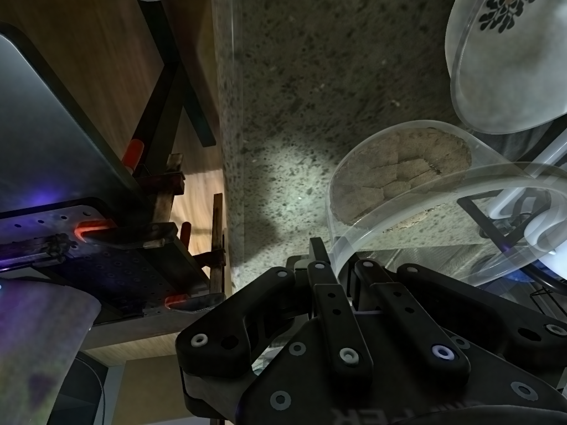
- How much distance separates the camera from the dish rack @ (561, 290)? Reply in plain English.
- From the viewpoint of this photo, the dish rack @ (561, 290) is 274 mm away.
- How much distance separates the camera from point (12, 40)? Reply in plain English.
- From the viewpoint of this photo, point (12, 40) is 175 mm away.
- How much distance separates the camera from point (365, 331)? Reply in plain English.
- From the viewpoint of this photo, point (365, 331) is 85 mm away.
- How much distance separates the camera from point (112, 37)? Reply in plain English.
- From the viewpoint of this photo, point (112, 37) is 860 mm away.
